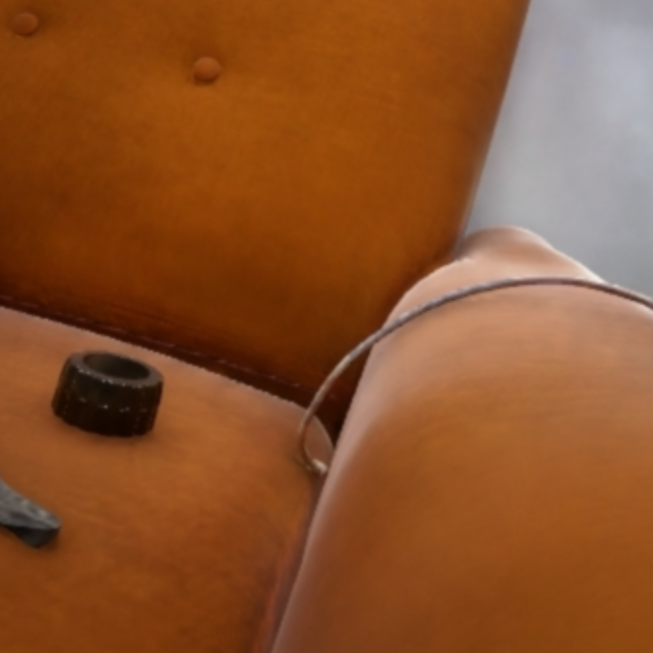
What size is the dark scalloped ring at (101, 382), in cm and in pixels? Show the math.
Real size ≈ 5.9 cm
Edges: (57, 381), (158, 406)
Apparent size = √((158 - 57)² + (406 - 381)²) = 104 px
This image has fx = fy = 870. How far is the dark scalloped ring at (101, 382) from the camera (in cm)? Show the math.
Distance = focal length × real size / apparent size = 870 × 5.9 / 104 = 49.4 cm
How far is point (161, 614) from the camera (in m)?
0.350
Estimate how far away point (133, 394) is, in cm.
49.9
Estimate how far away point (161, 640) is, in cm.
33.6
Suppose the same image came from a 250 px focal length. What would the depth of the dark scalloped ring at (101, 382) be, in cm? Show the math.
Distance = focal length × real size / apparent size = 250 × 5.9 / 104 = 14.2 cm
